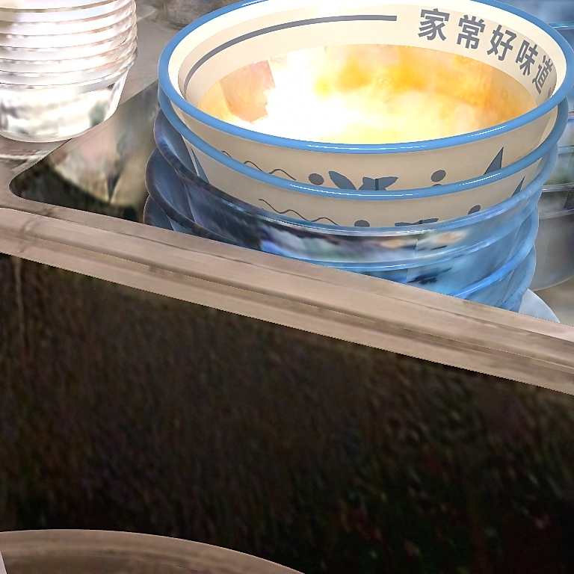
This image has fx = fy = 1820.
If you stretched a string from the surface at (278, 214) straight to the surface at (365, 149), how long would it be in m? Leave out the unit.
0.057
Quick one: depth of the surface at (563, 415) in m? Leave out the unit.
0.711
Find the depth of the surface at (262, 506). Answer in m. Leave out the unit.
0.813
Depth to the surface at (19, 119), please. Answer in m. Leave out the unit.
0.899
Need depth of the surface at (203, 142) from the camera. Answer in m. Leave out the unit.
0.843
